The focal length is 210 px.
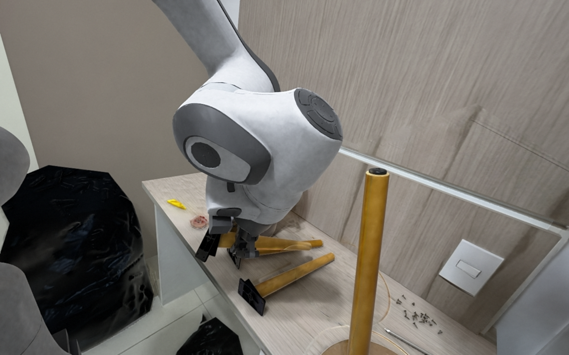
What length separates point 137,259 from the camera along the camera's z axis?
1.07 meters

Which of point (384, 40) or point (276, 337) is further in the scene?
point (384, 40)

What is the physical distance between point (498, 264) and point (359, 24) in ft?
2.30

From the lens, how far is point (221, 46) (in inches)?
10.23

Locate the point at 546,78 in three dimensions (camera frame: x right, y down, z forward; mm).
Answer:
(488, -185, 395)

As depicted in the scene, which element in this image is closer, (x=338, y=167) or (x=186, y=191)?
(x=338, y=167)

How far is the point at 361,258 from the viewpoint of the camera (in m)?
0.28

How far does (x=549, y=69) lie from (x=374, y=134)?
1.093ft

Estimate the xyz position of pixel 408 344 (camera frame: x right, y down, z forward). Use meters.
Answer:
(0.280, 0.379, 0.480)

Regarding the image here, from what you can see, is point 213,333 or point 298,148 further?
point 213,333

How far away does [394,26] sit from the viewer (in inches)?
21.52

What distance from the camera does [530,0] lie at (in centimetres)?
39.3

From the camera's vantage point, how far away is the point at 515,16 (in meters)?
0.41

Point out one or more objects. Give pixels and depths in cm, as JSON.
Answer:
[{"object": "partly assembled round table", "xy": [369, 268], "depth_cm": 27.9}, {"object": "white light switch", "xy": [472, 254], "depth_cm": 50.5}]

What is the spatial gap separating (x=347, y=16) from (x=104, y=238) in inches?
46.09

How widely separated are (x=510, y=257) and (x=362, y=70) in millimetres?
576

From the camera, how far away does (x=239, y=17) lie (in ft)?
3.09

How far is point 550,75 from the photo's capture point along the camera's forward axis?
15.43 inches
